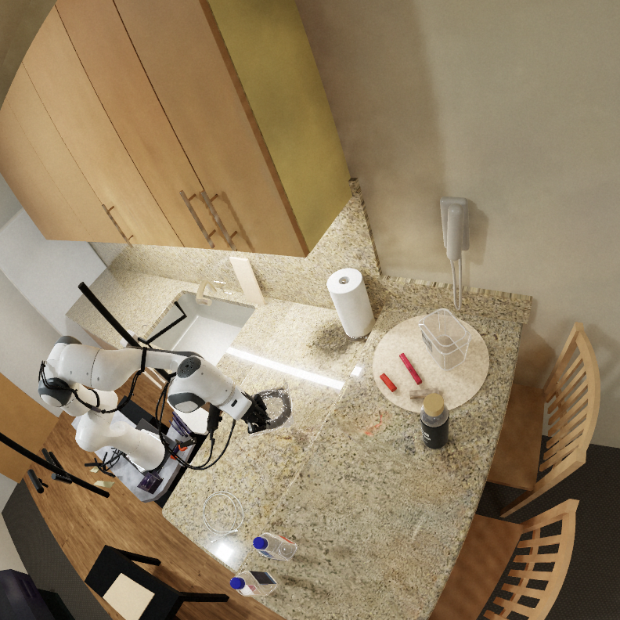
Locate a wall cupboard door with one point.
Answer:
(161, 148)

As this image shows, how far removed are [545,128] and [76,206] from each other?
1.844m

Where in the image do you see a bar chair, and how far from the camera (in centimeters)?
(522, 440), 106.0 centimeters

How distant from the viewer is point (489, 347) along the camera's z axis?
3.363 ft

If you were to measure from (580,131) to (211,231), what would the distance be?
999 millimetres

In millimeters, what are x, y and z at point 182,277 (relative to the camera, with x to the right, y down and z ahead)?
(-801, -199, 2082)

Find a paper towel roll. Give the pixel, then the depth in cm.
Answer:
(353,312), 125.5 cm

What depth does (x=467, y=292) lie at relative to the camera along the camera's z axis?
1.065 metres

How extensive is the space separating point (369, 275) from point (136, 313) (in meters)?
1.565

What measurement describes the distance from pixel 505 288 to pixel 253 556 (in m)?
1.115

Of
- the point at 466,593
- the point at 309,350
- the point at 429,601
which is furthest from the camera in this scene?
the point at 309,350

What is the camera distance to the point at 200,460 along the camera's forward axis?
1.217m

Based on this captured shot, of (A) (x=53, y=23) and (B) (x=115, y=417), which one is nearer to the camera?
(A) (x=53, y=23)

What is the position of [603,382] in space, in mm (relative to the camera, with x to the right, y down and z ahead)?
(1169, 302, 1028)

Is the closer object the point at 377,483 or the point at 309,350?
the point at 377,483

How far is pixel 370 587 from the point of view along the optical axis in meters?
0.675

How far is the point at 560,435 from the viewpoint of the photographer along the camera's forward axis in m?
0.873

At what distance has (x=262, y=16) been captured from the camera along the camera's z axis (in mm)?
554

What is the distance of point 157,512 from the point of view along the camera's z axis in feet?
6.367

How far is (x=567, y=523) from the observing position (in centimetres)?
54.4
